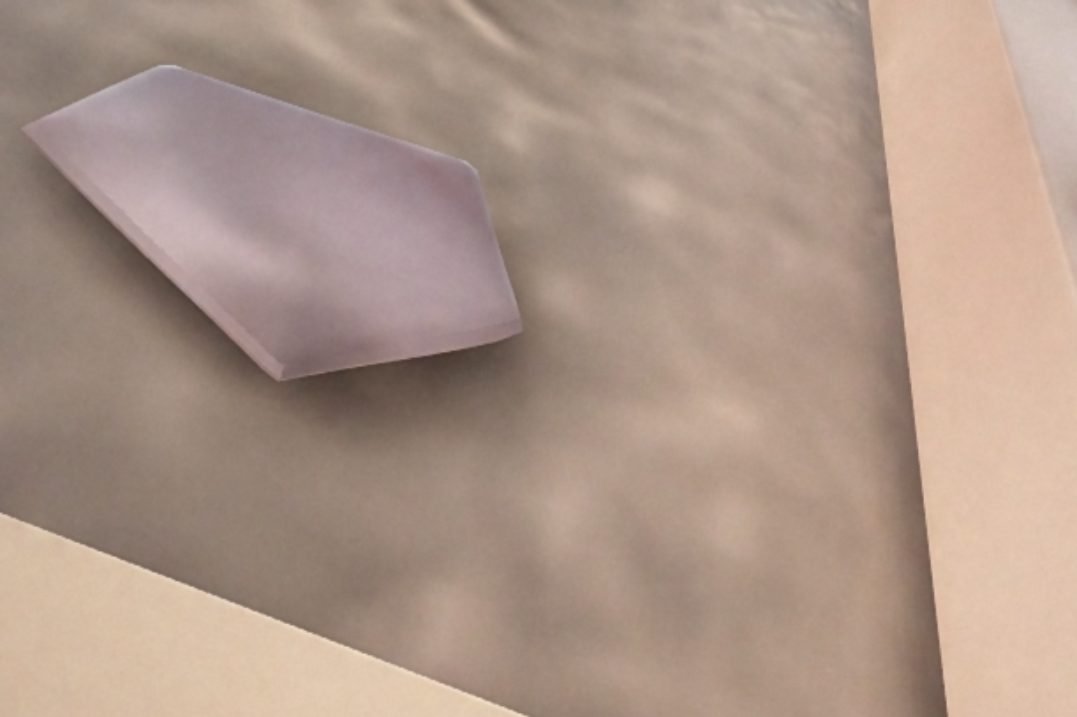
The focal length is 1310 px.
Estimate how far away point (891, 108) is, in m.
0.25
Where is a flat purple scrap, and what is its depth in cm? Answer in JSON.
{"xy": [284, 185], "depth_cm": 14.2}
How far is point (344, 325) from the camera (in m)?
0.14
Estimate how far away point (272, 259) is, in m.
0.14
